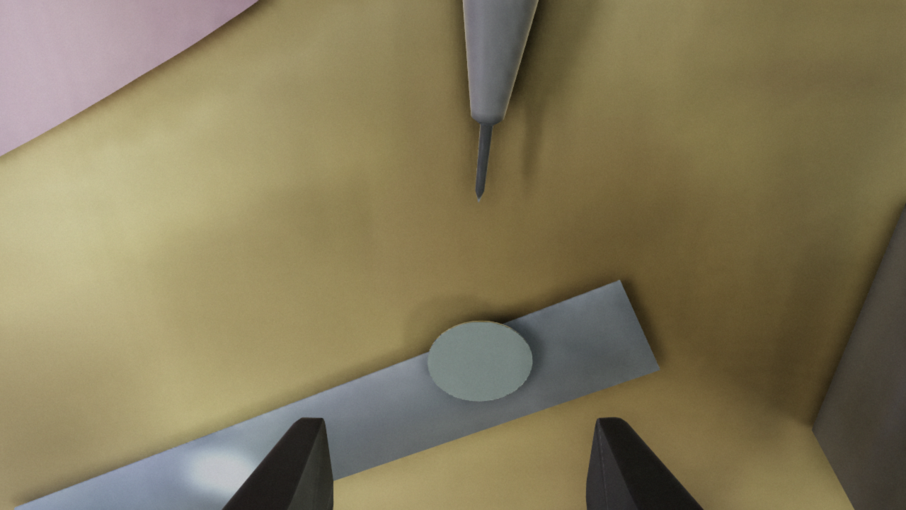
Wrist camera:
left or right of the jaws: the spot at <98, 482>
To bring the tool in line with the spot at <98, 482>, nudge it left.

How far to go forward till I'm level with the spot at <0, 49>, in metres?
Along the gripper's pointing direction, the spot at <0, 49> lies ahead of the fingertips by 0.025 metres.

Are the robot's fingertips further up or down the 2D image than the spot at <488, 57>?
In the 2D image, the robot's fingertips appear further down.

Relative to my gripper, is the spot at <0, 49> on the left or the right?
With the gripper as reference, the spot at <0, 49> sits to the left.

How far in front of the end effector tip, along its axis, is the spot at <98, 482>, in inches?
Measured along the approach axis, the fingertips are short of the spot at <98, 482> by 0.9 inches.

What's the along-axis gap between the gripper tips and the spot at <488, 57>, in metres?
The forward distance from the fingertips along the approach axis to the spot at <488, 57> is 0.018 metres.

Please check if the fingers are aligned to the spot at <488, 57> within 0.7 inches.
no

